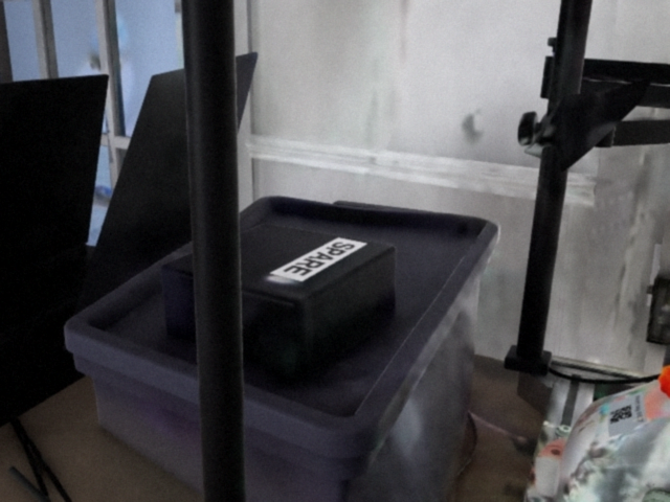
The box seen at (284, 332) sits 18.3 inches from the camera.
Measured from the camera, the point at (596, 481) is 18.9 inches away.
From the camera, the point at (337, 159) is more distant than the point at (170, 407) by 40.4 inches.
